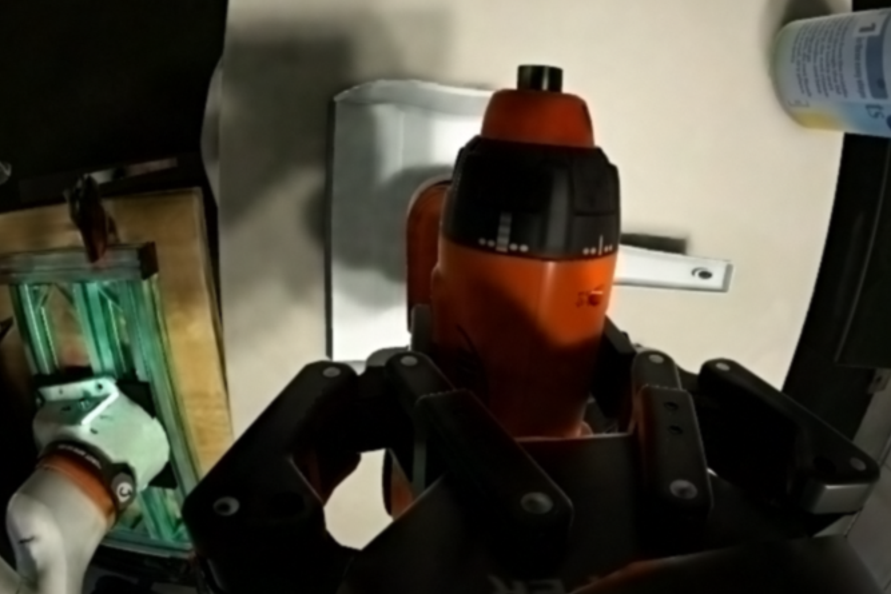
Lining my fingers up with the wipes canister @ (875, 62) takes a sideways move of 29.7cm right.
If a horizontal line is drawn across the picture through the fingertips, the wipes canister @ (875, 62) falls above it.
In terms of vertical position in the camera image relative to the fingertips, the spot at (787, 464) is further down.
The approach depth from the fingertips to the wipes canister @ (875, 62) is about 11.4cm.
